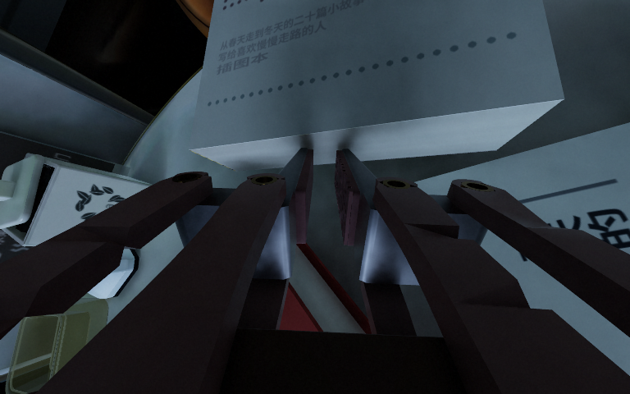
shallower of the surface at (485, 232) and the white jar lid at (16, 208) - the surface at (485, 232)
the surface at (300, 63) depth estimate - 10.2 cm
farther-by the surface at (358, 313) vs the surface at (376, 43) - 2.2 cm
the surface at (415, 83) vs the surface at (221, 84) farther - the surface at (221, 84)
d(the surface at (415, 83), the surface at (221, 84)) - 10.8 cm
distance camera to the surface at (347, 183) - 6.1 cm
